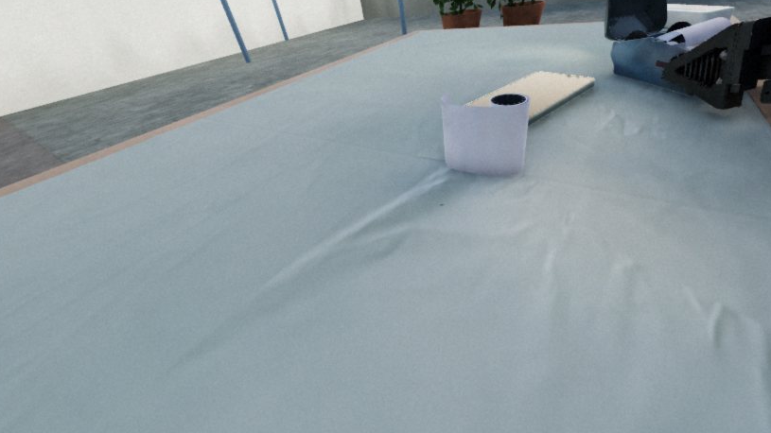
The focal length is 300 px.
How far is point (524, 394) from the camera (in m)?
0.117
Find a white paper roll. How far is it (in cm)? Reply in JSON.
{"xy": [497, 129], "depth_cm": 21.9}
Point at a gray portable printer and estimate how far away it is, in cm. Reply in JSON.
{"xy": [637, 0], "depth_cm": 38.7}
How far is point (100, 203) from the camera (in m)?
0.285
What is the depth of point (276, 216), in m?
0.232
